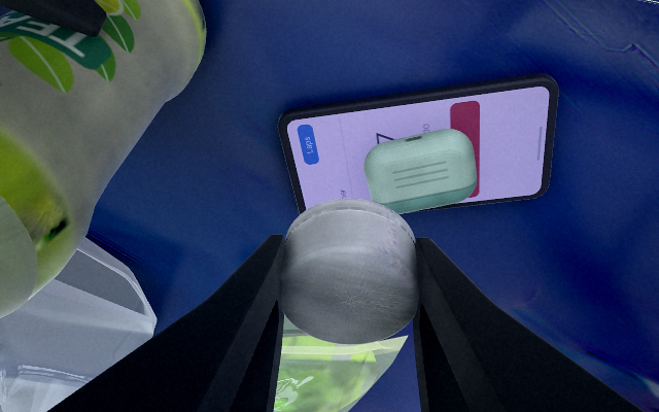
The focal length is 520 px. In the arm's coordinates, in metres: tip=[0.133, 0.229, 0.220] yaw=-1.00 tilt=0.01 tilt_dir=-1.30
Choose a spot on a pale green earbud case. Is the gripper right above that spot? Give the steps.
Pale green earbud case: at (422, 160)
Spot straight below the gripper: (348, 15)
Offset right in the picture: about 0.041 m
Offset up in the picture: about -0.066 m
Picture right, in the arm's axes = (cos(yaw), sin(yaw)) = (cos(-1.00), sin(-1.00)) = (0.540, -0.841)
Picture up, in the arm's axes = (-sin(yaw), cos(yaw)) = (0.841, 0.540)
Move = offset right * picture right + offset up * picture up = 0.041 * (0.540, -0.841) + (-0.066) * (0.841, 0.540) = (-0.033, -0.070) m
Goal = tip + move = (0.133, 0.229) + (-0.033, -0.070) = (0.100, 0.159) m
Distance to move = sqrt((-0.033)^2 + (-0.070)^2) = 0.077 m
Lined up (within 0.02 m)? 0.077 >= 0.02, so no
